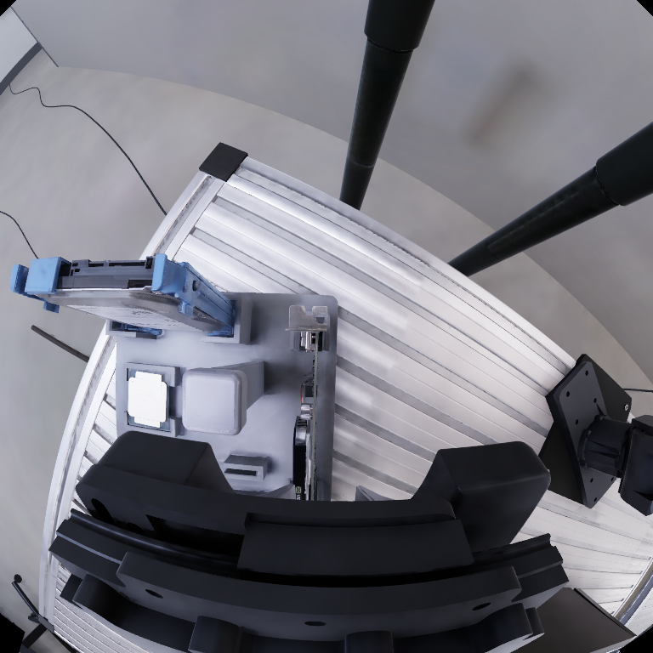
The range offset of the silver cpu chip near (154, 405) beyond the hard drive near (122, 290) is 4.9 in.
The camera is separated from the graphics card near (302, 323) by 6.1 in.
The camera sees the spot at pixel (90, 133) at a depth of 37.6 in.
Of the two, the spot at pixel (122, 98) and the spot at pixel (282, 334), the farther is the spot at pixel (122, 98).
The z-distance from the camera to the spot at pixel (240, 173) is 11.6 in.
Judging by eye, the spot at pixel (491, 91) is 20.0 in from the camera.
